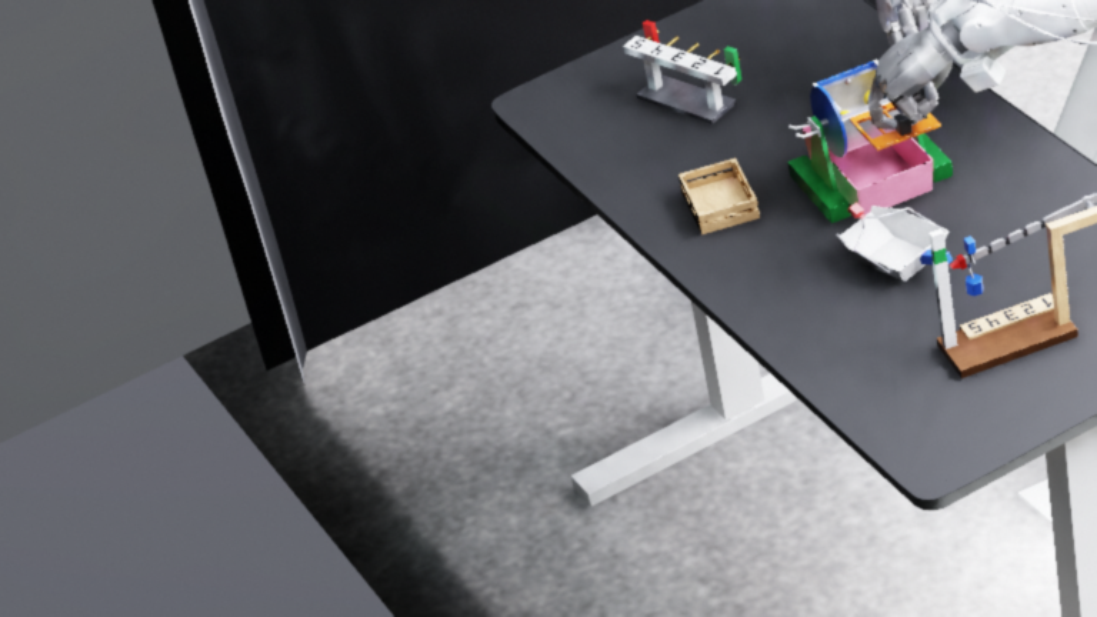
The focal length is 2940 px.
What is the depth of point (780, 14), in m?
4.652
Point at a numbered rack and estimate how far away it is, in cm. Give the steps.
Position in the image: (690, 104)
Edges: (668, 109), (688, 50)
Apparent span = √((688 - 668)² + (109 - 50)²) = 62 px
Actual span ≈ 9.8 cm
Depth = focal length × actual span / apparent span = 2940 × 9.8 / 62 = 464.7 cm
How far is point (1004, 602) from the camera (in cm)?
463.9
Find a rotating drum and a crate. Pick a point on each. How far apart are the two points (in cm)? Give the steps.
Rotating drum: pixel (830, 133), depth ≈ 419.9 cm
Crate: pixel (722, 192), depth ≈ 430.2 cm
Offset across the image ≈ 16.9 cm
Depth offset = 430.2 - 419.9 = 10.3 cm
Straight-line distance = √(offset across the image² + depth offset²) = √(16.9² + 10.3²) = 19.8 cm
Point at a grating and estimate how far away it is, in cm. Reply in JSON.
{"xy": [907, 133], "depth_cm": 406.7}
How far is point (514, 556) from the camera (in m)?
4.923
